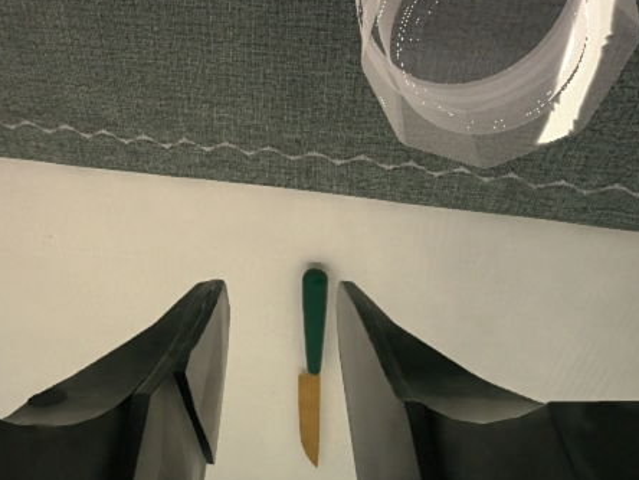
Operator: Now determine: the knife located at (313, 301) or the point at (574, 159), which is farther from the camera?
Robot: The knife located at (313, 301), I'd say.
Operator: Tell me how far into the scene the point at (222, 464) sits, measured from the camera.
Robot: Its depth is about 44.1 centimeters.
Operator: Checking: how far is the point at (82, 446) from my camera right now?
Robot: It's roughly 5.8 centimeters from the lens.
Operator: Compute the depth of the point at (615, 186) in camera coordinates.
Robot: I'd estimate 24.7 centimeters.
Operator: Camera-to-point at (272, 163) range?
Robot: The point at (272, 163) sits about 26.4 centimeters away.
